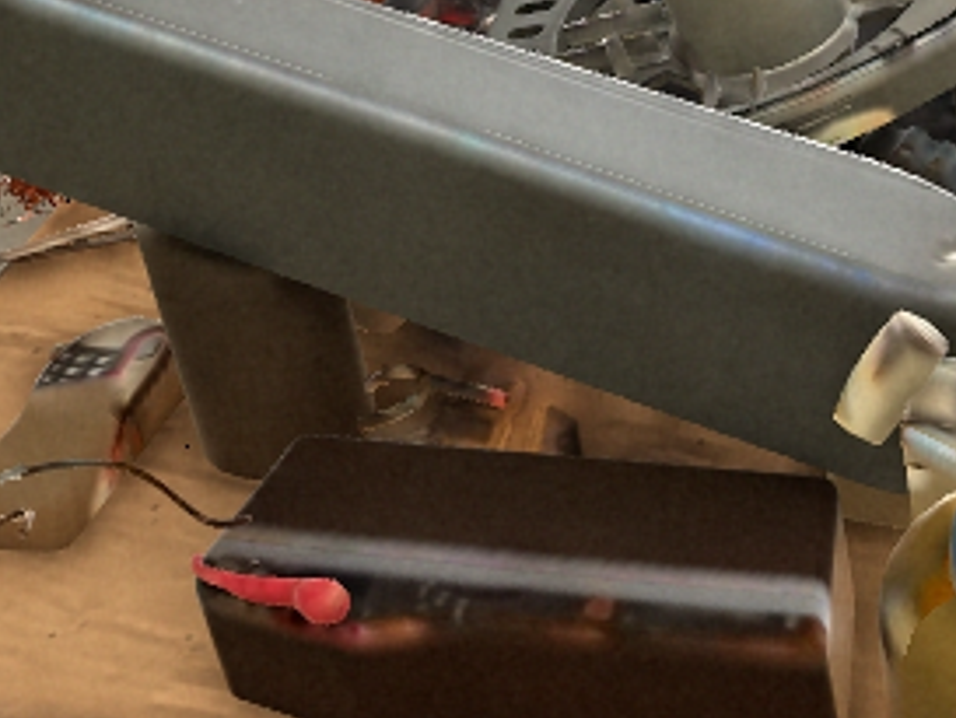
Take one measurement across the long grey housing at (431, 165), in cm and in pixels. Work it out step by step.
True size ≈ 8.1 cm
Edge pixels: (379, 311), (479, 35)
Size in pixels = √((479 − 379)² + (311 − 35)²) = 294 px
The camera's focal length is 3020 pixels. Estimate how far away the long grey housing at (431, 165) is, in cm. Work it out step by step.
Depth = focal length × true size / size in pixels = 3020 × 8.1 / 294 = 83.2 cm
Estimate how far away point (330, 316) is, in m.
0.870
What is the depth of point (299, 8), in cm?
83.7
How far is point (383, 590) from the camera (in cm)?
78.1
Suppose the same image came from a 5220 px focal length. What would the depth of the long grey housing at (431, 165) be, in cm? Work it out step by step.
Depth = focal length × true size / size in pixels = 5220 × 8.1 / 294 = 143.8 cm
